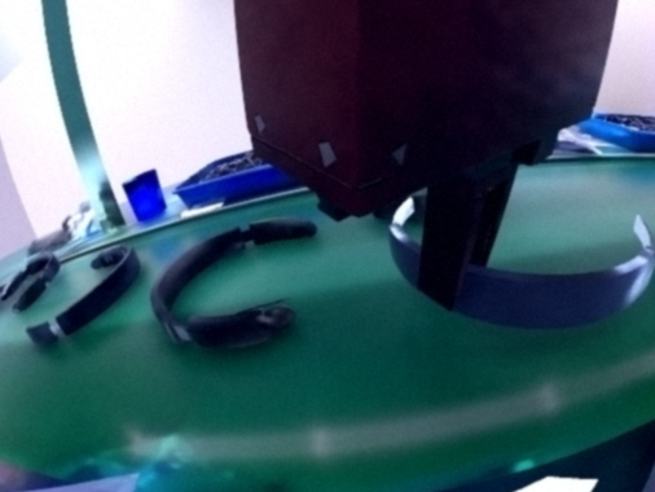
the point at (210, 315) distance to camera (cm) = 26.6
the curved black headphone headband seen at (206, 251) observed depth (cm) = 34.2
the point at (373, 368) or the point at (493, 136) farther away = point at (373, 368)
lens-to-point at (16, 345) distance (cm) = 31.2
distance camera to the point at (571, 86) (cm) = 9.6
